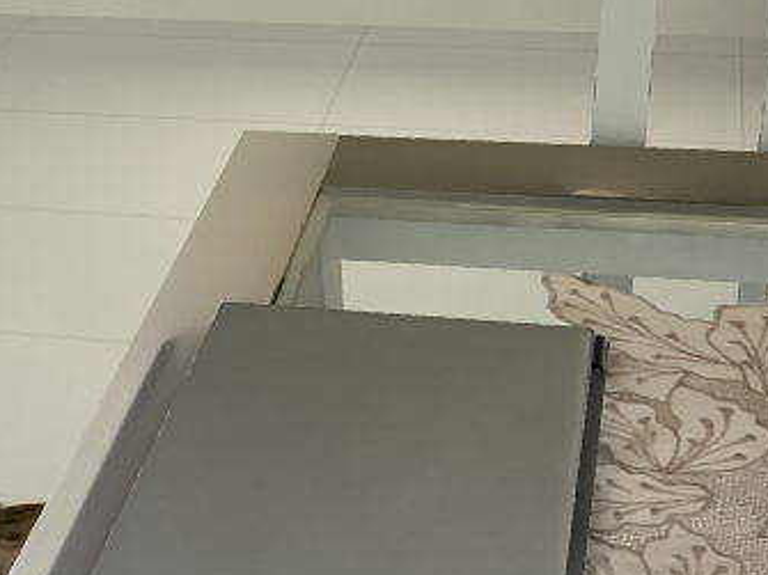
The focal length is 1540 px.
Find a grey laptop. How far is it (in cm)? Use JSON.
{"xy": [386, 555], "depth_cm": 81.7}
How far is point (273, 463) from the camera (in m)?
0.887
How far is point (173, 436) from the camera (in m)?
0.914
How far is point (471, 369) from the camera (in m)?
0.949
